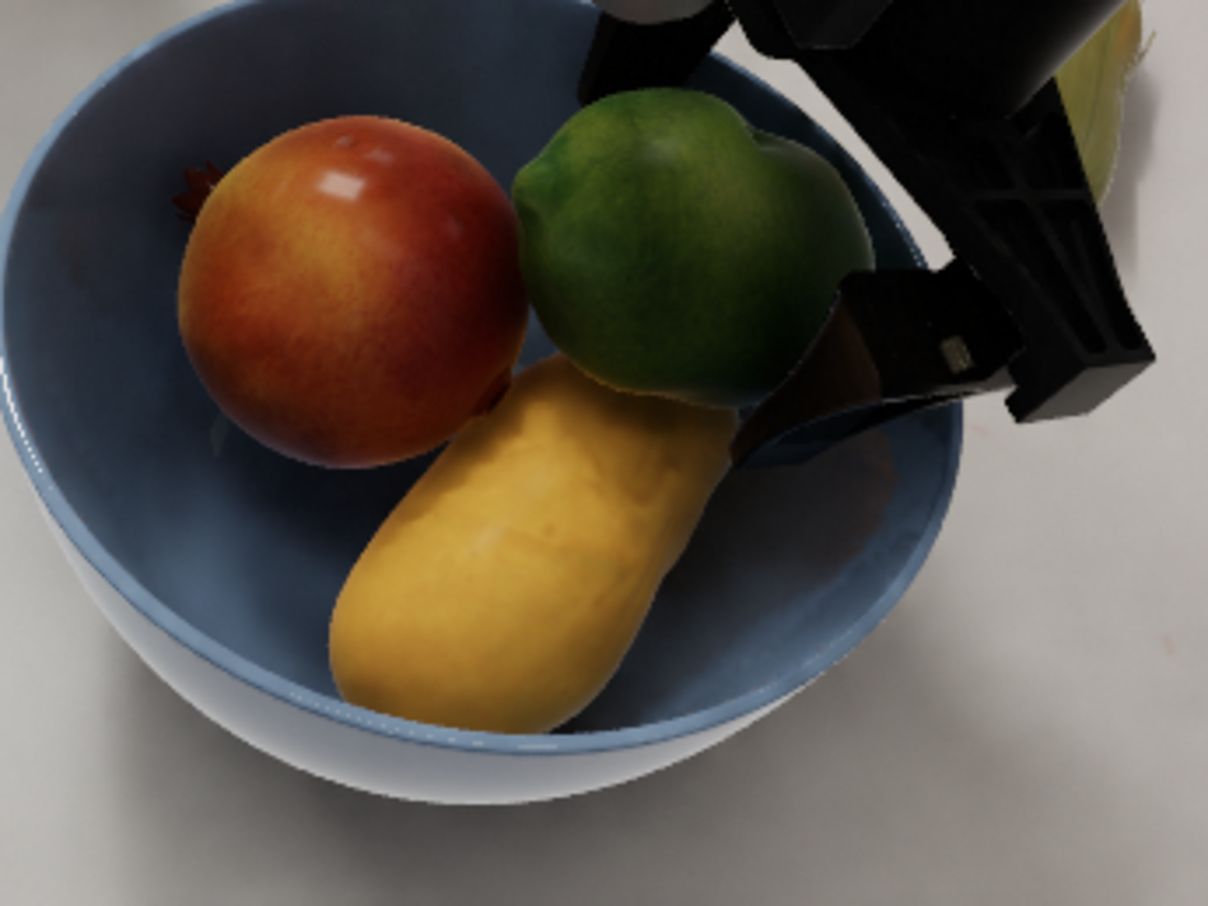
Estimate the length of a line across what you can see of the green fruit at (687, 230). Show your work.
Real size ≈ 6.7 cm
Edges: (578, 370), (764, 133)
Size in the image = √((764 - 578)² + (370 - 133)²) = 301 px
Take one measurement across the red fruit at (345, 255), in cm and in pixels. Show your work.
Real size ≈ 7.6 cm
Edges: (323, 118), (379, 465)
Size in the image = √((379 - 323)² + (465 - 118)²) = 351 px
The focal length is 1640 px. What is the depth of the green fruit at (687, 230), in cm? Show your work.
Distance from the camera = focal length × real size / size in the image = 1640 × 6.7 / 301 = 36.5 cm
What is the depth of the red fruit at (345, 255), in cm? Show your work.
Distance from the camera = focal length × real size / size in the image = 1640 × 7.6 / 351 = 35.5 cm
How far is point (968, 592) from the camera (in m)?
0.439
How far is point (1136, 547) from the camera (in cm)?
46.5
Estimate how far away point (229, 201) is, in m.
0.345
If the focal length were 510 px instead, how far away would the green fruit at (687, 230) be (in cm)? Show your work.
Distance from the camera = focal length × real size / size in the image = 510 × 6.7 / 301 = 11.4 cm
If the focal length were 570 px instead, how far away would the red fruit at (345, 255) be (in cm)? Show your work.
Distance from the camera = focal length × real size / size in the image = 570 × 7.6 / 351 = 12.3 cm
